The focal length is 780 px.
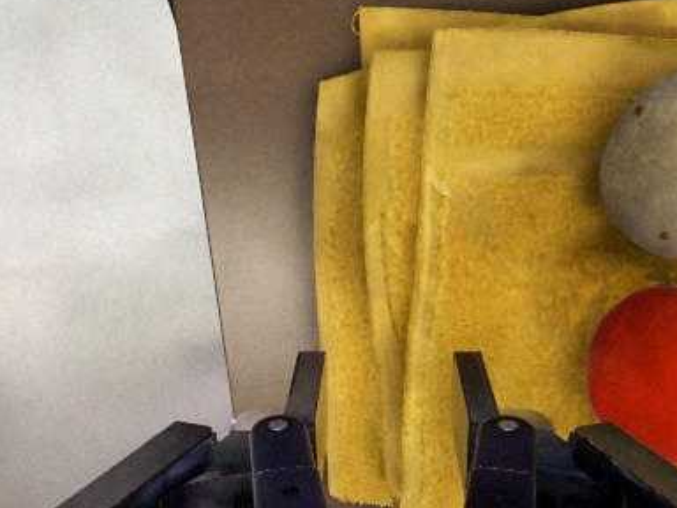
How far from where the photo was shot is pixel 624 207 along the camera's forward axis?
0.702 ft

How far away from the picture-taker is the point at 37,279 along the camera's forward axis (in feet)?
3.205

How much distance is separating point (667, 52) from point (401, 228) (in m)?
0.094

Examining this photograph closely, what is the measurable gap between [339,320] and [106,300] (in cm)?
78.9

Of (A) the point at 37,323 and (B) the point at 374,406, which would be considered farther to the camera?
(A) the point at 37,323

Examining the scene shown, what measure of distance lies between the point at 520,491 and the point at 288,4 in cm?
16.2

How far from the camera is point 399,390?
0.883 feet

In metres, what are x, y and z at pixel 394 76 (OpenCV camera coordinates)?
(0.017, -0.053, 0.231)

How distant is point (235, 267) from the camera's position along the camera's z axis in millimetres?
260

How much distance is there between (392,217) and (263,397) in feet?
0.273

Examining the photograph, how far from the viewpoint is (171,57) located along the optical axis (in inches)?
35.92

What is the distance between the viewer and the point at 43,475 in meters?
1.058

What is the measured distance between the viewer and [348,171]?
0.246m

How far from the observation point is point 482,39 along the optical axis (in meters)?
0.222

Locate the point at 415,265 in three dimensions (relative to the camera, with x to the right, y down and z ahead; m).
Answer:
(0.024, 0.004, 0.243)
